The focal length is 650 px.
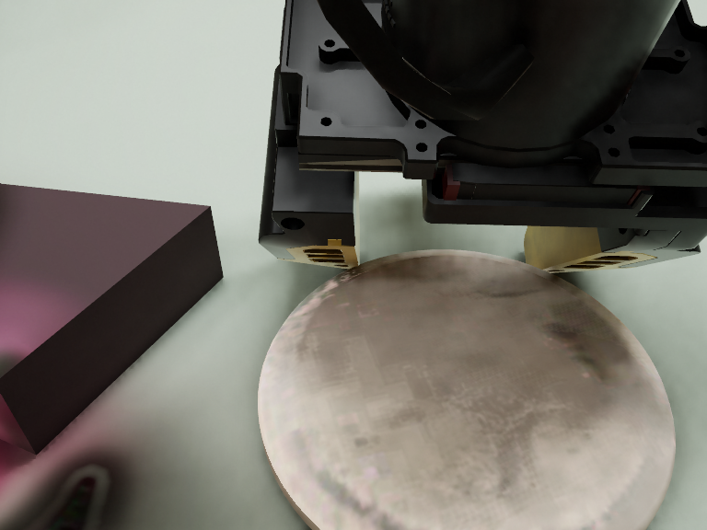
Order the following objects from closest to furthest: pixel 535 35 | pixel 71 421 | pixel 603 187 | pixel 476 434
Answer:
1. pixel 535 35
2. pixel 603 187
3. pixel 476 434
4. pixel 71 421

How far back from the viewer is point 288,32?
149 mm

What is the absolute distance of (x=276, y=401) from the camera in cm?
17.6

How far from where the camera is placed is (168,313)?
0.208 m

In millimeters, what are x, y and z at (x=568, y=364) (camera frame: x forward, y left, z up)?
(180, -60, -28)

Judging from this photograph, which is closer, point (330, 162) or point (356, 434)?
point (330, 162)

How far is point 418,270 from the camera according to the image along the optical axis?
210mm

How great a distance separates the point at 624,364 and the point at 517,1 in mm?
115

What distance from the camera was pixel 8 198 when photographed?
21.3 cm

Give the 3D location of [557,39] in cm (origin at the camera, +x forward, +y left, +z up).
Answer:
(10.9, -3.4, 3.8)

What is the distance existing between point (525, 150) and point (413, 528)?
0.088 metres

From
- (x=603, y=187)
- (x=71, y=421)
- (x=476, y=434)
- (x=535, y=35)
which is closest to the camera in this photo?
(x=535, y=35)

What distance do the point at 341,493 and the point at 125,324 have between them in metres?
0.083

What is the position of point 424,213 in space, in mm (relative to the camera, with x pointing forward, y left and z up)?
(150, -16, 12)

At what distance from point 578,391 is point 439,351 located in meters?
0.038

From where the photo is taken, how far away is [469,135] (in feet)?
0.441

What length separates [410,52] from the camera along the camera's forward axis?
128 millimetres

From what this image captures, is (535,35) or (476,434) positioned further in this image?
(476,434)

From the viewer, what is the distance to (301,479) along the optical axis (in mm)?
160

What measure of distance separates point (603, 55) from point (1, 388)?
0.152 m

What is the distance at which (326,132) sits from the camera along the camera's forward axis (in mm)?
135

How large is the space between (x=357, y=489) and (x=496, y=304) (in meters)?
0.074

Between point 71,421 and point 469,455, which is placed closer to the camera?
point 469,455
